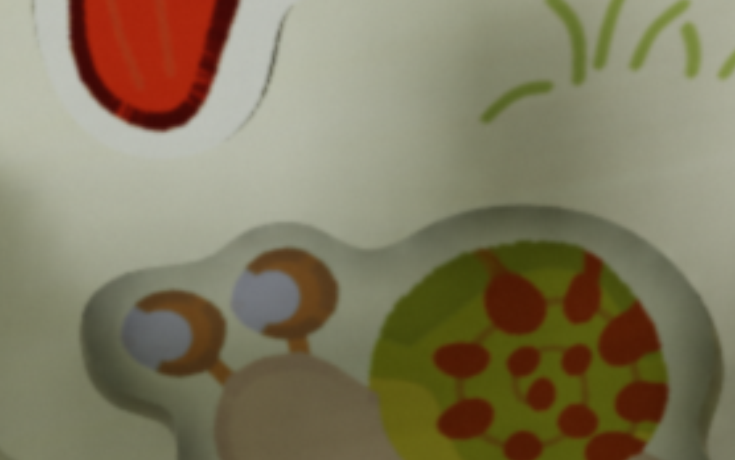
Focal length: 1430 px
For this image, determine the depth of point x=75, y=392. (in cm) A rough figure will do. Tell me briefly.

Point x=75, y=392 sits 16 centimetres from the camera.

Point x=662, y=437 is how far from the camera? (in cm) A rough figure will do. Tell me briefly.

Looking through the camera, point x=662, y=437 is about 17 centimetres away.

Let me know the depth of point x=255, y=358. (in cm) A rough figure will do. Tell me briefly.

Point x=255, y=358 sits 16 centimetres from the camera.

